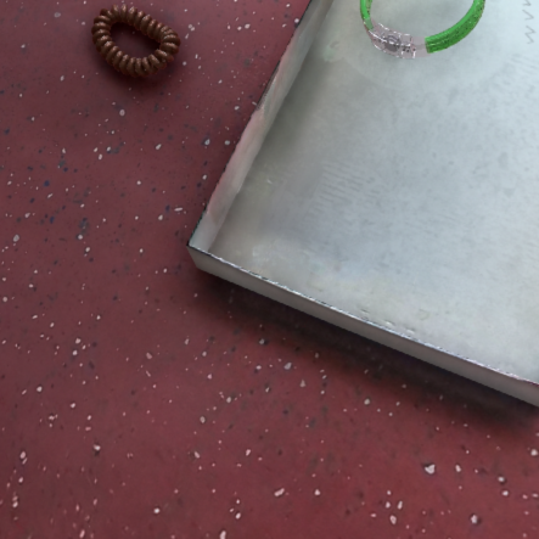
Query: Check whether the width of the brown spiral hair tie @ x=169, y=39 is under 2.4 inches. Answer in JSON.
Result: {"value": true}
